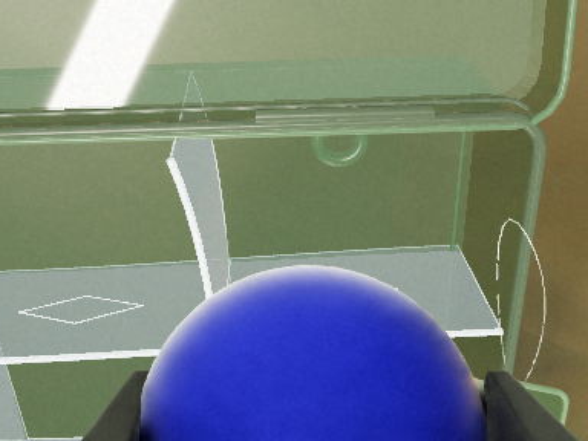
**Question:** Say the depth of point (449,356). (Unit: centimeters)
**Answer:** around 10.7 centimeters

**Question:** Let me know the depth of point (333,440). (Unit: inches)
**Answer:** around 3.7 inches

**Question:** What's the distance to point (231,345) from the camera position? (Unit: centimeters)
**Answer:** around 10.1 centimeters

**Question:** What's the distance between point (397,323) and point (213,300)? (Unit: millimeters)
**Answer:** around 26 millimeters

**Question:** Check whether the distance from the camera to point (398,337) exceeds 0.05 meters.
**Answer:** yes

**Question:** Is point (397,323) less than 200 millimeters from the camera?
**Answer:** yes

